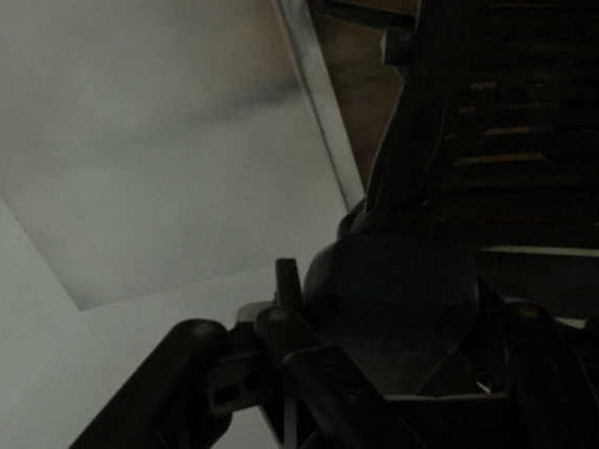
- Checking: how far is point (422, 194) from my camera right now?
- 0.439 m
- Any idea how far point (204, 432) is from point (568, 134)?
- 0.453 m
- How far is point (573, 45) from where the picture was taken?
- 0.425 m
